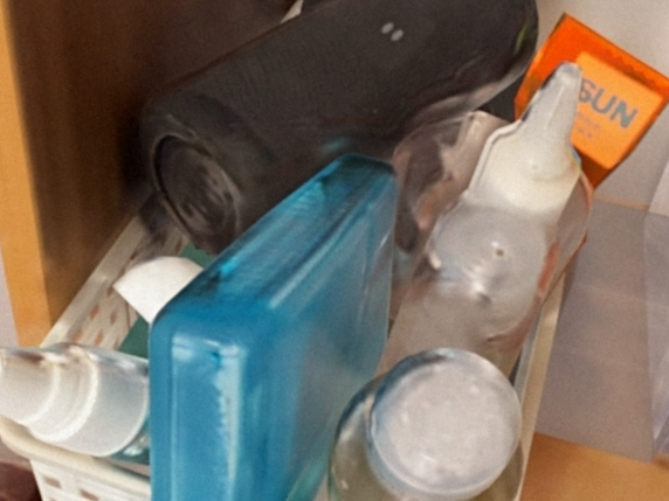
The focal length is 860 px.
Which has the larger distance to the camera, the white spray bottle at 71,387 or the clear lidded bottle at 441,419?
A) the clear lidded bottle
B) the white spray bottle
B
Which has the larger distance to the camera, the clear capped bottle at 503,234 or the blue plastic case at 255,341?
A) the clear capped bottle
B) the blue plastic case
A
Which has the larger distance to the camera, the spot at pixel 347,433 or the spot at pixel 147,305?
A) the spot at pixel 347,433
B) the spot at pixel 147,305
B
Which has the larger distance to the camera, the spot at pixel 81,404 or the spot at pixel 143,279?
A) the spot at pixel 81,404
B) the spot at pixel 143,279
B
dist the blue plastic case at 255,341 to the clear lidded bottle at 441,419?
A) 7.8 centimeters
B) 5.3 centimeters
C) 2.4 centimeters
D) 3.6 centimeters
D
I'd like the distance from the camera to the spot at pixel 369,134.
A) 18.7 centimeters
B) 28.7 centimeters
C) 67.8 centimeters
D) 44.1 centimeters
B
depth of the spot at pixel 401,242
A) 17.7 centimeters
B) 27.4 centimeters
B
